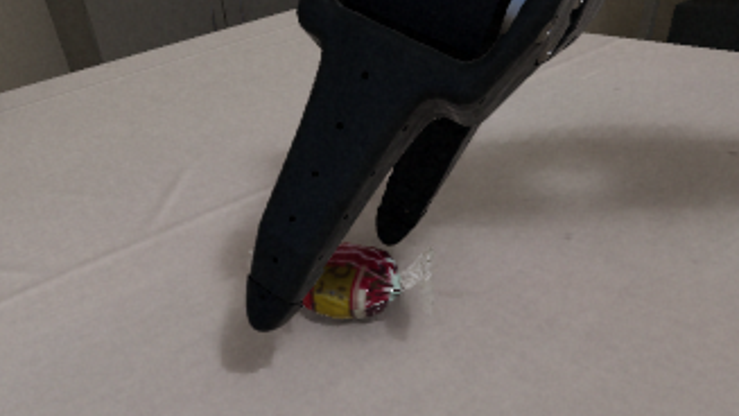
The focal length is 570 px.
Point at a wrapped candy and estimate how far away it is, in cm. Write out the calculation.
Location: (369, 270)
Edge pixels: (368, 316), (372, 246)
Size in the image = √((372 - 368)² + (316 - 246)²) = 70 px
Physical size ≈ 2.1 cm
Distance from the camera = focal length × physical size / size in the image = 570 × 2.1 / 70 = 17.1 cm
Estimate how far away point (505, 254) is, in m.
0.18
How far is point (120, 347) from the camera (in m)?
0.17
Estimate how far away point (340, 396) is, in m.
0.15
